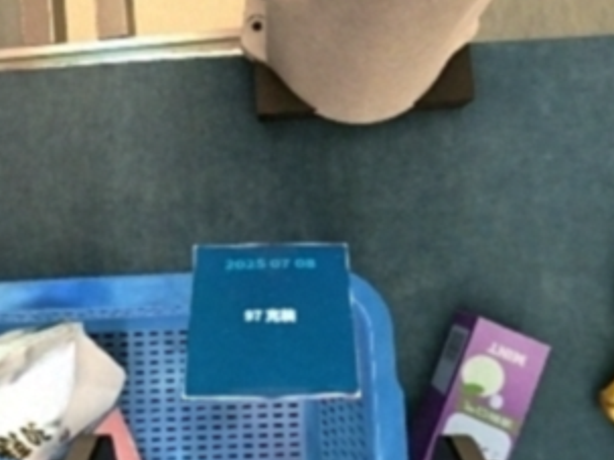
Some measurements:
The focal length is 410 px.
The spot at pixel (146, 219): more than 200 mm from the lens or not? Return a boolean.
true

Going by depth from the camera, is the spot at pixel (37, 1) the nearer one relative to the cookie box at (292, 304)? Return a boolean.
false

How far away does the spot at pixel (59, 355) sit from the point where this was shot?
214 mm

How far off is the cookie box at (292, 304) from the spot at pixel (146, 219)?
234 mm

